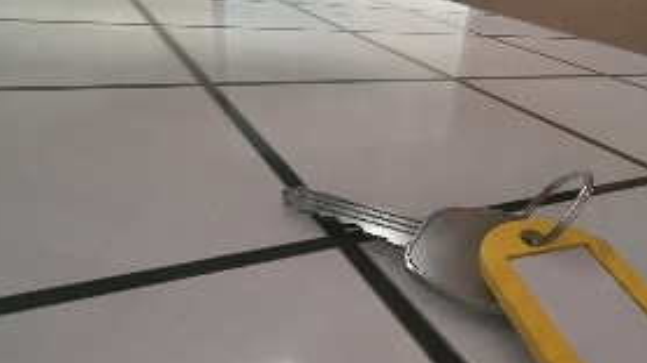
spatial distance the point at (217, 50) to the key at (450, 243): 16.3 cm
d(the point at (238, 285), the point at (150, 233)): 2.1 cm
farther item, the key at (450, 243) vs the point at (217, 50): the point at (217, 50)
closer: the point at (599, 94) or the point at (603, 12): the point at (599, 94)
farthest of the point at (406, 89) and the point at (238, 285): the point at (406, 89)
measured distance the point at (599, 94) to the point at (33, 292): 21.5 cm
the point at (33, 292) depth value: 7.2 cm
